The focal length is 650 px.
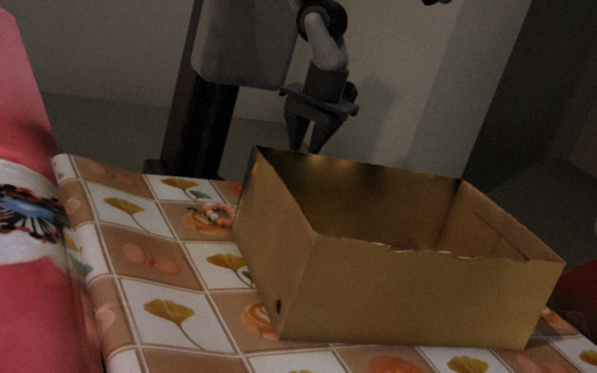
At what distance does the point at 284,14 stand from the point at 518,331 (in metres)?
0.683

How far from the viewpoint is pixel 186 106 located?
1.299 metres

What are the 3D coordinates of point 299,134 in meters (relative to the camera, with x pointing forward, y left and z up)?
(0.950, -0.002, 0.075)

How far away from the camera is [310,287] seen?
62.1 cm

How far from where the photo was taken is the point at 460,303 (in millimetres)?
691

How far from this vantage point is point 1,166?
74.0cm

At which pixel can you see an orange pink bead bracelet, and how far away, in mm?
(209,207), 843 mm

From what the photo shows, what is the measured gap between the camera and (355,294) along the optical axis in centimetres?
64.1

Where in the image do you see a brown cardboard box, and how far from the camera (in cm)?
[407, 254], 63.6 cm

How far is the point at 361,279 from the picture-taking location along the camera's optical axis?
634 mm

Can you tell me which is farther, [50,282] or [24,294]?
[50,282]

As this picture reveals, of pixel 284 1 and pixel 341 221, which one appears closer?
pixel 341 221

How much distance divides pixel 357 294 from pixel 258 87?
64.7 centimetres

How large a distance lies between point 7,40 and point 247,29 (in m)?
0.503

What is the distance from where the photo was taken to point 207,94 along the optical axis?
51.28 inches

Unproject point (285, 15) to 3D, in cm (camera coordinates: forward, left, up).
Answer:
(115.6, 2.3, 30.4)

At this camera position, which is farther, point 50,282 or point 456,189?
point 456,189

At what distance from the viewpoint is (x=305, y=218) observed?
2.048ft

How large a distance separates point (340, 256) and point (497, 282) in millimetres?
193
